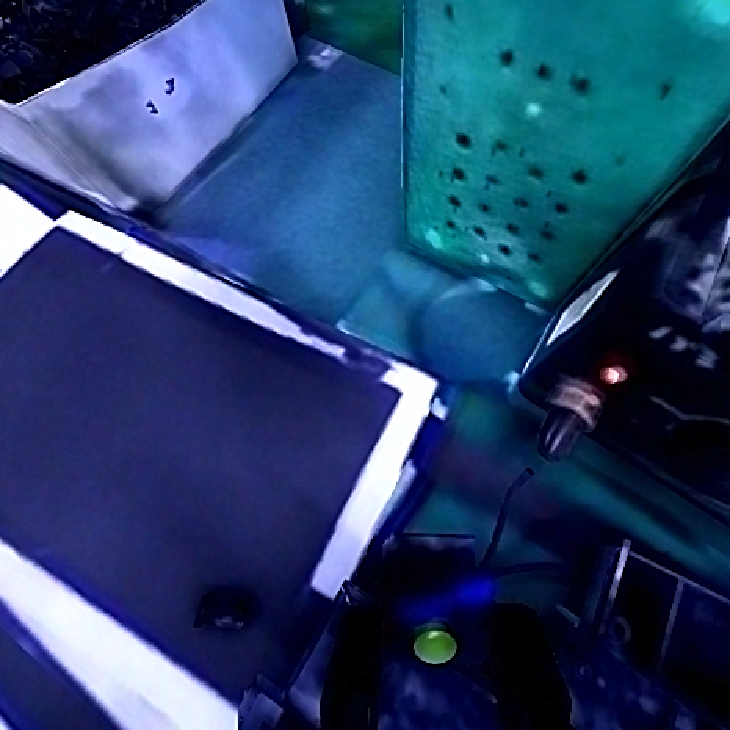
Find the depth of the spot at pixel (412,61). Measure in cm. Reply in plain English. -> Around 10.5 cm.
What's the range from the camera to the spot at pixel (331,520)? Measure in cm. Reply in plain English. -> 15.3 cm or so.
Find the real distance, not the image one, between the spot at pixel (412,61) and the spot at pixel (400,279). Measure in cm. Reply in plain English. -> I get 10.2 cm.
